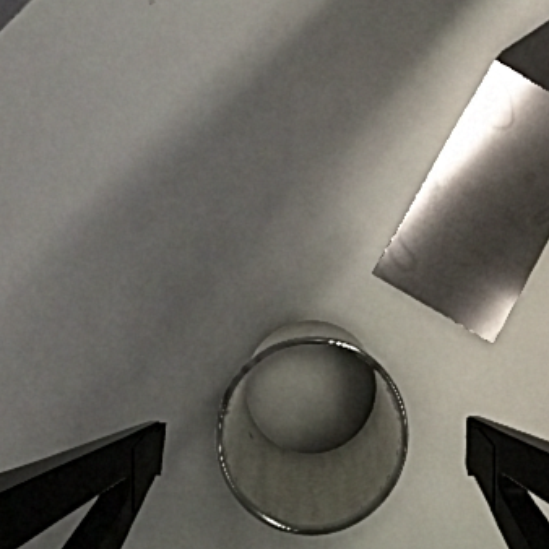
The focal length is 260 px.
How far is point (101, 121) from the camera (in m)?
0.131
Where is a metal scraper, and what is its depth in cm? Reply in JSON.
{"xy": [543, 158], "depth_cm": 13.4}
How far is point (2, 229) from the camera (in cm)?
12.9
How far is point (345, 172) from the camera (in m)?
0.133
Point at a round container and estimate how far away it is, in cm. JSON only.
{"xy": [273, 484], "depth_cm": 10.6}
